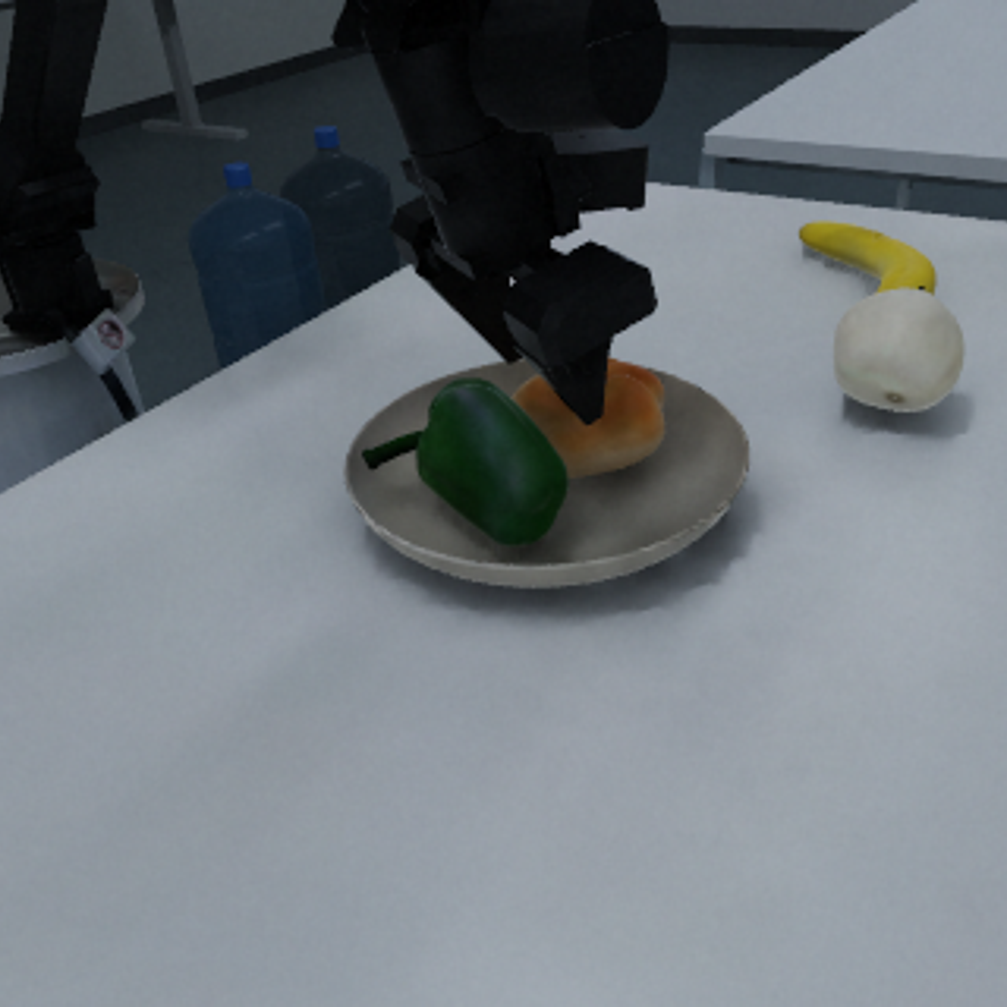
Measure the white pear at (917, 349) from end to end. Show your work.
Physical span ≈ 7.3 cm
Edges: (833, 349), (965, 349)
Span in pixels = 965 - 833 = 132 px
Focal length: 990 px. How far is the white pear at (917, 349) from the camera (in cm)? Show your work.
Depth = focal length · physical span / span in pixels = 990 · 7.3 / 132 = 54.8 cm
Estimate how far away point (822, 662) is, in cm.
44.0
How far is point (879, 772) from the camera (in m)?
0.39
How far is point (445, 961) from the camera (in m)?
0.33
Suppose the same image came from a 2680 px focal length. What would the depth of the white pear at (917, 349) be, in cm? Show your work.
Depth = focal length · physical span / span in pixels = 2680 · 7.3 / 132 = 148.2 cm
